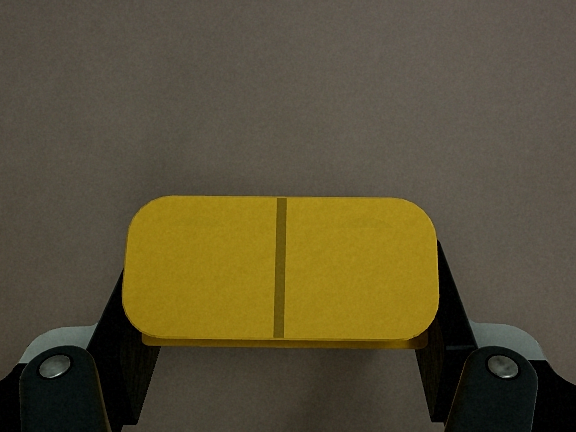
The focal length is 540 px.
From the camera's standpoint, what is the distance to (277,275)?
0.327ft

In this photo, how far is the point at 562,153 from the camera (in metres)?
0.17

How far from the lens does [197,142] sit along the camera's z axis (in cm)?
17.2

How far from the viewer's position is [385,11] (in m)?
0.17

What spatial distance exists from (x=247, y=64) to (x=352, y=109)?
1.44 inches

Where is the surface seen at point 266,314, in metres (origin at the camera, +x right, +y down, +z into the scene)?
(-0.004, 0.018, 0.098)

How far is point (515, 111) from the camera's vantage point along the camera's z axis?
0.17 metres

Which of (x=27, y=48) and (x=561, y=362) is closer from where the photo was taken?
(x=561, y=362)

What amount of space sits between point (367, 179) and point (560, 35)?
7.6 centimetres

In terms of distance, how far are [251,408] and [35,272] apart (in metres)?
0.08

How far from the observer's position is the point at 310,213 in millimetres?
102

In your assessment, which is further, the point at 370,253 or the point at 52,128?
the point at 52,128

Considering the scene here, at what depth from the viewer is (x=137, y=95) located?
0.575ft

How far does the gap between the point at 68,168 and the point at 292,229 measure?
0.336 feet

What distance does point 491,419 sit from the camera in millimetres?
81

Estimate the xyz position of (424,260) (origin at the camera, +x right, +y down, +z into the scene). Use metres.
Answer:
(0.025, 0.008, 0.099)

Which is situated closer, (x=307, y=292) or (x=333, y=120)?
(x=307, y=292)
